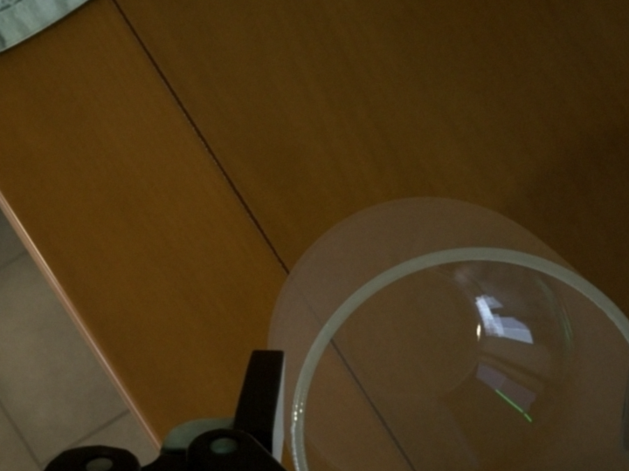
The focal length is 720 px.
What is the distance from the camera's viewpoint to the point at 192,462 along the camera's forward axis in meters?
0.109

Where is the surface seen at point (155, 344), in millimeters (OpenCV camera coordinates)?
(-65, 45, 291)

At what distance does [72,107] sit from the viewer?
0.948 ft

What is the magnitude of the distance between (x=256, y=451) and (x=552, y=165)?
21.7 centimetres

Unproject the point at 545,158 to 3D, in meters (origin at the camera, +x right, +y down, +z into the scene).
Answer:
(0.092, -0.031, 0.292)

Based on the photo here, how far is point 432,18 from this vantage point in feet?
0.951

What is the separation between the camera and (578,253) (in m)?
0.293

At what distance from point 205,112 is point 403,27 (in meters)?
0.086

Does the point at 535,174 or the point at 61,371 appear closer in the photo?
the point at 535,174

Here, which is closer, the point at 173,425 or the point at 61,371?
the point at 173,425

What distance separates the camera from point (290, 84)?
11.41 inches

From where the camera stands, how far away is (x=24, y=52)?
288 millimetres

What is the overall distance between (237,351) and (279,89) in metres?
0.108

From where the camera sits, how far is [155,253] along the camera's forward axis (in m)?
0.291

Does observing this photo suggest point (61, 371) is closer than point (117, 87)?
No

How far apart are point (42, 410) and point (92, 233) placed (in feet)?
3.236

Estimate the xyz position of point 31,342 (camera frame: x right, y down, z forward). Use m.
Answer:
(-0.462, 0.175, 1.162)

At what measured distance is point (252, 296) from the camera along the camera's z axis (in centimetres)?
29.1

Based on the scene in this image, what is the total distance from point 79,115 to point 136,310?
8.3 centimetres

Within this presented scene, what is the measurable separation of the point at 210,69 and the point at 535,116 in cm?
13.2

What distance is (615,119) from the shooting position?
29.2 cm
